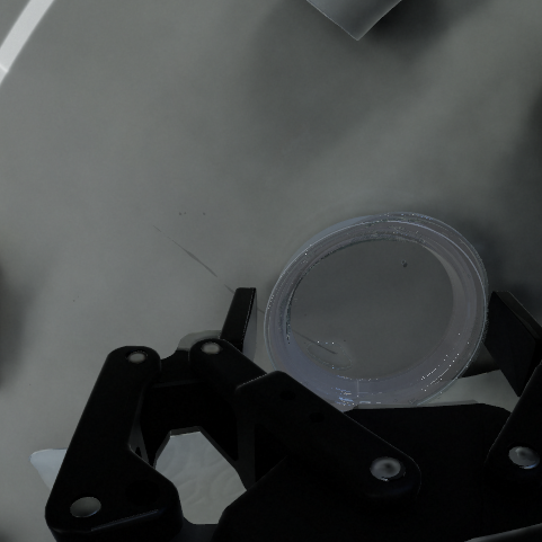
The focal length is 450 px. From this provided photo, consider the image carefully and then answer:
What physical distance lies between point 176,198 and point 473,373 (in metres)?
0.14

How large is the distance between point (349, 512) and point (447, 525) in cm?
1.7

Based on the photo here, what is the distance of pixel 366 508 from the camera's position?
67mm

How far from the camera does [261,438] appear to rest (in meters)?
0.09

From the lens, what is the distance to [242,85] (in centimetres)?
13.7

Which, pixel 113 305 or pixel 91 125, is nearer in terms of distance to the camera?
pixel 91 125

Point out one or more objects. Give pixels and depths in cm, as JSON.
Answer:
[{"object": "clear lid", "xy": [387, 314], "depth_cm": 16.4}]

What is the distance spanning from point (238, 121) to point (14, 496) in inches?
10.64

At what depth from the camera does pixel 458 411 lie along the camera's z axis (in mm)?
91

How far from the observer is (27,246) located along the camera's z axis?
0.540ft

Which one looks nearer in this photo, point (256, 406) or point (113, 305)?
point (256, 406)

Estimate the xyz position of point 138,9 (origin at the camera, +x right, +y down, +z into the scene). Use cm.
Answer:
(-4.5, -8.6, 12.8)

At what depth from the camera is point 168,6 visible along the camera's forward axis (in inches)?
5.01

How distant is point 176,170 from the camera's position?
0.15 metres

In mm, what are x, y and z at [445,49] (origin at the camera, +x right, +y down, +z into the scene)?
(58, -72, 128)

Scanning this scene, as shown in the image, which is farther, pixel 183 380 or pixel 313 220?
pixel 313 220

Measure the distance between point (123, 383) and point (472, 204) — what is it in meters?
0.13

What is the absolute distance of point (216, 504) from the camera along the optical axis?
0.645 ft
